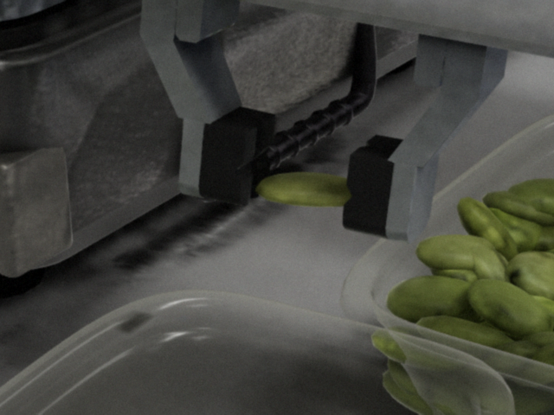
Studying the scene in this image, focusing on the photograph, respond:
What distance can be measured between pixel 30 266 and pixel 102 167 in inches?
1.56

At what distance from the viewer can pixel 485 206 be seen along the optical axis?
0.479 m

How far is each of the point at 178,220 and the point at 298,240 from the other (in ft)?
0.144

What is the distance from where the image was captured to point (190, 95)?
0.353m

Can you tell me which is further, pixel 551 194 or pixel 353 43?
pixel 353 43

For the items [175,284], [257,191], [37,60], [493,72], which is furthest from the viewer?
[175,284]

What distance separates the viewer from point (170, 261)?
54.5 centimetres

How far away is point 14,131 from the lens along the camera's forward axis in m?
0.459

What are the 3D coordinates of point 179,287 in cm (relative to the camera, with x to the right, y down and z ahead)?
(-3.1, 2.5, 52.9)

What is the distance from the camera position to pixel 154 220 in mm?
572

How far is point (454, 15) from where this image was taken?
319mm

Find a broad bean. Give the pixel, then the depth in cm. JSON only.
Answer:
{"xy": [316, 183], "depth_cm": 36.0}

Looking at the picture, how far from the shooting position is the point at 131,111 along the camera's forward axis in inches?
19.39

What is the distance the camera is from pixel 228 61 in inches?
20.74

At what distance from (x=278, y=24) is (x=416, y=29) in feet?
0.732

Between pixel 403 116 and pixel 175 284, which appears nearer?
pixel 175 284

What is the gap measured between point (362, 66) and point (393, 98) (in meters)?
0.071

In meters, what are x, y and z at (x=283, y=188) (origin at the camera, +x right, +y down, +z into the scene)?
(0.001, -0.004, 0.359)
